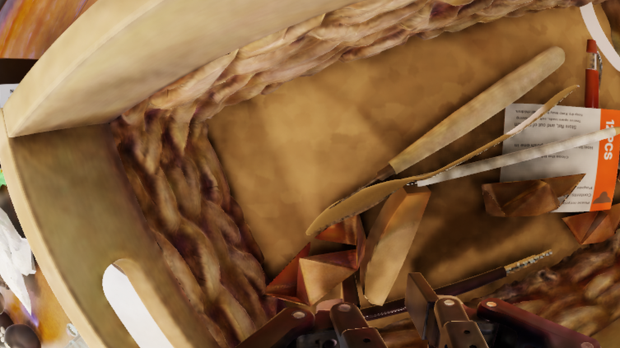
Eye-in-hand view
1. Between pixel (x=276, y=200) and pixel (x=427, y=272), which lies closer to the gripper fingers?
pixel (x=427, y=272)
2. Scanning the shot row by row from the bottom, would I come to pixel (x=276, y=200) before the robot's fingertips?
no
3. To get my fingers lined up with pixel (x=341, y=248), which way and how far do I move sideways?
left 2 cm
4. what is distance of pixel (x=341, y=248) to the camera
~17 cm
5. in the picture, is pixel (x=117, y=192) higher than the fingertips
yes
